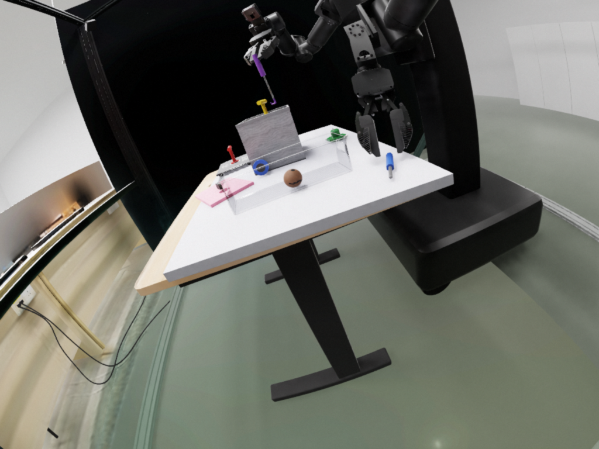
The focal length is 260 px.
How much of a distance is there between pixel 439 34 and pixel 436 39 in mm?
23

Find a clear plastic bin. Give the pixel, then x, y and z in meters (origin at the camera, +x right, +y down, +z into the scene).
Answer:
(264,189), at (-0.064, -0.065, 0.476)

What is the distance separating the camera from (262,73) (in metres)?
0.638

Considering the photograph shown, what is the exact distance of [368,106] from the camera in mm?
463

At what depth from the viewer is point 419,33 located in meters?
0.375

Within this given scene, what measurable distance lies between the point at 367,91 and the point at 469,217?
55.3 centimetres

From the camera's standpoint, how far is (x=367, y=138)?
0.483 metres

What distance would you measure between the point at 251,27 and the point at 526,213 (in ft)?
3.827

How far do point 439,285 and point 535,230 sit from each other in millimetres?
473

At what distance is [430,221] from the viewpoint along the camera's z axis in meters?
0.780

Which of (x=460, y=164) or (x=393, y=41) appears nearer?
(x=393, y=41)

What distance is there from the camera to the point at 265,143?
0.663 m

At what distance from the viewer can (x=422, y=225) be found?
777mm

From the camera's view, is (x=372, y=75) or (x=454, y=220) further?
(x=454, y=220)

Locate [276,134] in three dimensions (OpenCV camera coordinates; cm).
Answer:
(-5.9, -23.5, 65.4)

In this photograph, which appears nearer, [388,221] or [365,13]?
[365,13]

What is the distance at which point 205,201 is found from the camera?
62.5cm

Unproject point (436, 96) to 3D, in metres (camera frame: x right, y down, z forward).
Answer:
(0.437, -0.407, 0.685)
